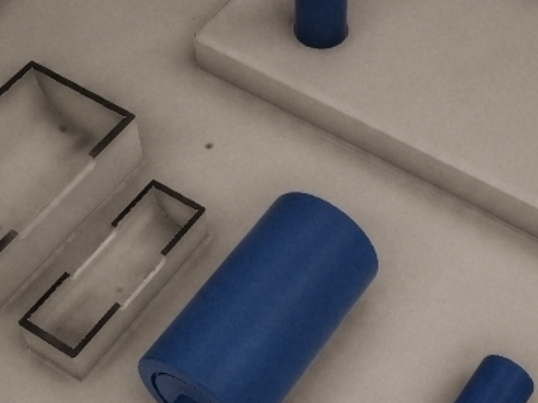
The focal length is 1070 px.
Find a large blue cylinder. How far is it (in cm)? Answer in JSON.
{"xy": [214, 359], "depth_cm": 24.0}
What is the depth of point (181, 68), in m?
0.337
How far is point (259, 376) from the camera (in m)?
0.243
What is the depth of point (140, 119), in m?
0.324
